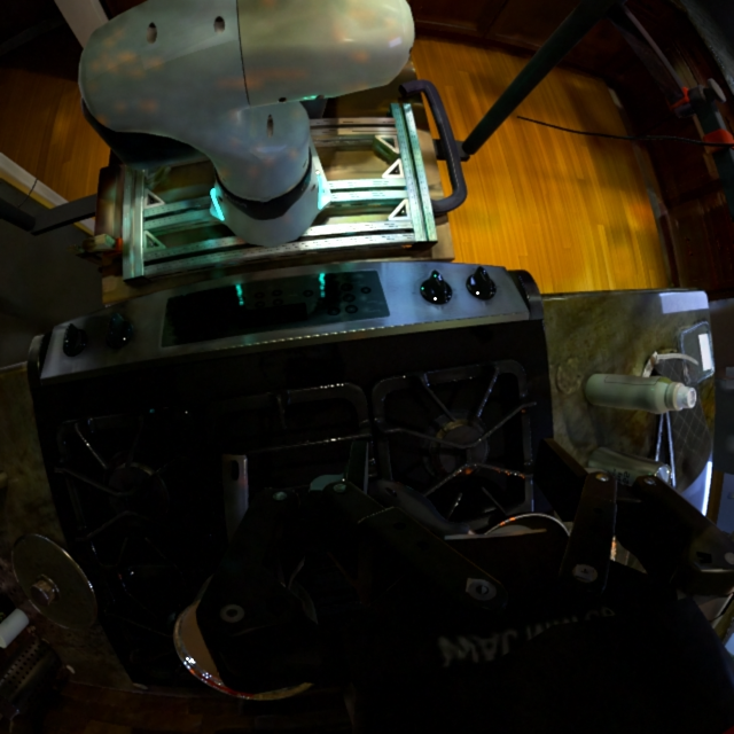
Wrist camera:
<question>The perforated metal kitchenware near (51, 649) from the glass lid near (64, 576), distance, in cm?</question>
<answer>Approximately 26.0 cm.</answer>
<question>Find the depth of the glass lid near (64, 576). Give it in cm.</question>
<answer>Its depth is about 38.7 cm.</answer>
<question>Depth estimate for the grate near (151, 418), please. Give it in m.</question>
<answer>Roughly 0.408 m from the viewpoint.</answer>
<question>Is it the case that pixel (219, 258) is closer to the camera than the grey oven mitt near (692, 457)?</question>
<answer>yes</answer>
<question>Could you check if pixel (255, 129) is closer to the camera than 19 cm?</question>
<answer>no</answer>
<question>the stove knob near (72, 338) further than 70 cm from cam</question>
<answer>no</answer>
